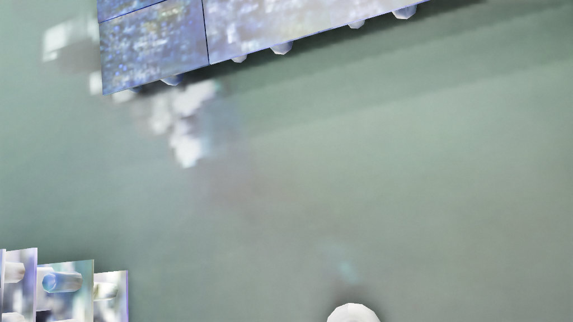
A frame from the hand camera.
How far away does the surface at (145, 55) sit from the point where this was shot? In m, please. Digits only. 0.171
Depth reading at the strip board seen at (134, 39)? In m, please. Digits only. 0.174
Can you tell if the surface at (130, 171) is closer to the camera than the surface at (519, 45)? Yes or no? No.
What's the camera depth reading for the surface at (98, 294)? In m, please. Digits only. 0.162
